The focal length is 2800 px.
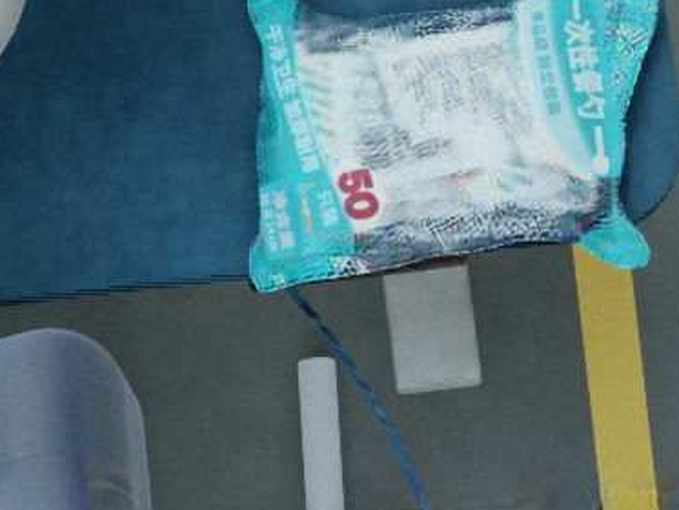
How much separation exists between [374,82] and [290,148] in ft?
0.195

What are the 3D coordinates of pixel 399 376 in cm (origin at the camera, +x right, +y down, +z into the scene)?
(4.9, 9.8, 228.0)

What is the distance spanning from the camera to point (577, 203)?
153.9 cm

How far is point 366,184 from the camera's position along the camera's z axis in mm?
1535

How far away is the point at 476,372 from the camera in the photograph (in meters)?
2.278

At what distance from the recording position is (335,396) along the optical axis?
228.9cm

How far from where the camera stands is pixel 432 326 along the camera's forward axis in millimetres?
2289

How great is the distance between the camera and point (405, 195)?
1.536 metres

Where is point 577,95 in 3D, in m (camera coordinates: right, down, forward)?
(0.132, -0.088, 1.556)

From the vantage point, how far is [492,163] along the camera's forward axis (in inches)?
60.42

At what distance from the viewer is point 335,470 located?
2.267 m

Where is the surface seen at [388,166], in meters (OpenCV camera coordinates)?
(0.027, -0.048, 1.537)

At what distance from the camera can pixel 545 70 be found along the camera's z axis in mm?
1551
